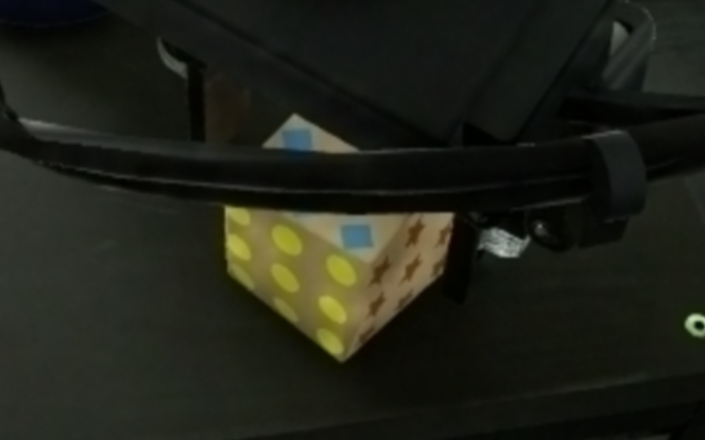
Between pixel (97,110) and pixel (538,30), which is further from where the shot was taken?
[A] pixel (538,30)
[B] pixel (97,110)
-> B
Between pixel (372,114) and pixel (13,189), which is further from where the shot was taken?
[A] pixel (13,189)
[B] pixel (372,114)
-> A
the depth at pixel (572,337)?
[A] 31 inches
[B] 3 inches
[C] 7 inches
[D] 14 inches
-> D
What distance is pixel (540,357) from the camera at?
[A] 14 inches
[B] 7 inches
-> A
Find the depth of pixel (23,357).
[A] 47 inches
[B] 21 inches
[C] 31 inches
[D] 14 inches
-> D
